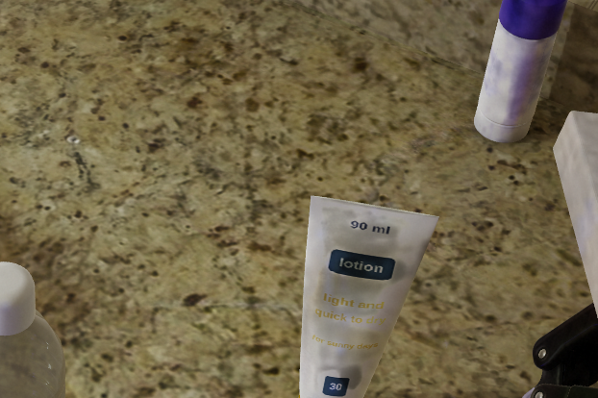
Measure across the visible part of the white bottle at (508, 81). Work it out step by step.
Real span ≈ 3.5 cm
Edge pixels: (484, 76), (541, 90)
Span in the image = √((541 − 484)² + (90 − 76)²) = 59 px
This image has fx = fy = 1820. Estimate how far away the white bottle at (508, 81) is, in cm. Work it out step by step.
Distance from the camera = focal length × real span / span in the image = 1820 × 3.5 / 59 = 108.0 cm
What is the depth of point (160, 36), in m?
1.197
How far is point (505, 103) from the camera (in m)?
1.111
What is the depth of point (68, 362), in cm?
101.1
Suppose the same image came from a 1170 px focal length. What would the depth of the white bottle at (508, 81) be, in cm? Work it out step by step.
Distance from the camera = focal length × real span / span in the image = 1170 × 3.5 / 59 = 69.4 cm
